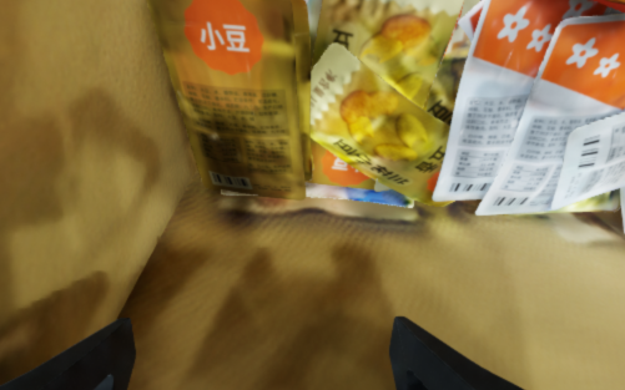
spatial distance the gold snack packet @ (198,30) to the spot at (311,280):
0.126 m
spatial distance the spot at (286,207) to the spot at (155,71):
0.105 m
spatial distance the spot at (258,117) to the spot at (139,295):
0.101 m
spatial distance the spot at (41,358) to the spot at (614,62):
0.253 m
